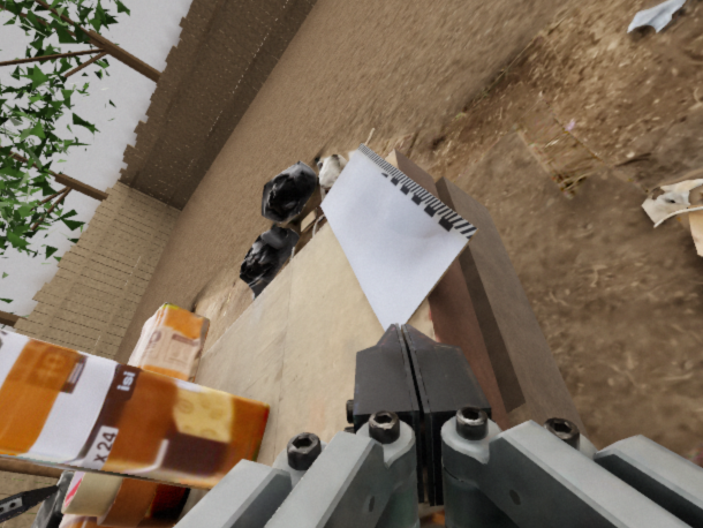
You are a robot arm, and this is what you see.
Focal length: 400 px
The estimated depth of the tall cardboard box @ (141, 430) from the camera is 16.6 in.
Seen from the camera, the brown tape roll @ (167, 498) lies at a depth of 23.2 in.
The range from the camera to the surface at (431, 223) is 15.0 in.
From the viewpoint of this photo, the surface at (660, 336) is 17.5 in away.
The additional distance from the camera to the surface at (438, 30), beyond the surface at (284, 421), is 30.3 in.
